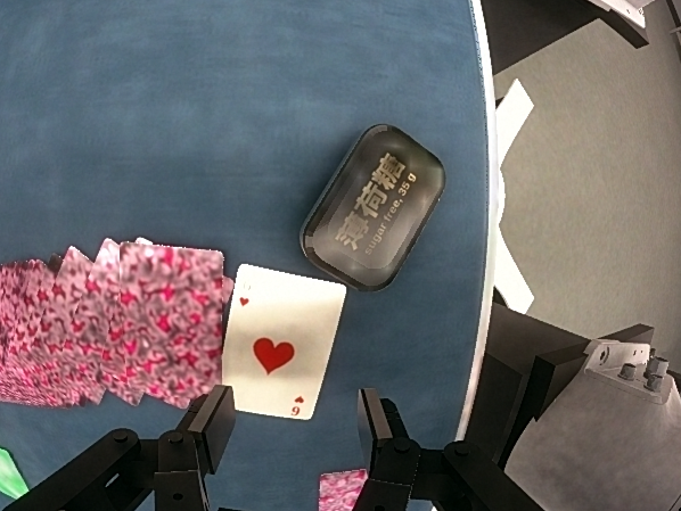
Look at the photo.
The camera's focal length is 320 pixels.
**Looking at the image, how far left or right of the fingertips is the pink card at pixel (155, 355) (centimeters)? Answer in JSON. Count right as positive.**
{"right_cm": -7.8}

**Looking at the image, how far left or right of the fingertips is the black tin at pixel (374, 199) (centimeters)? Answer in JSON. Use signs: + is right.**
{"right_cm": 3.5}

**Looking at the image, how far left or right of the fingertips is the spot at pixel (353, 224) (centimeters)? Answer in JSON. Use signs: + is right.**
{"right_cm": 2.5}

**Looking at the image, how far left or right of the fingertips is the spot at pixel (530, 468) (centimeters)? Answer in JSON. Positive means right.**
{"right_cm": 17.0}

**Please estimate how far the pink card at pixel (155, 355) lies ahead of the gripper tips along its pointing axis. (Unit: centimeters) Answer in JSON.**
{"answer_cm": 2.7}

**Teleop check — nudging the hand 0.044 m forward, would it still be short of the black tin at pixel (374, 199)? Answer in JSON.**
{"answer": false}

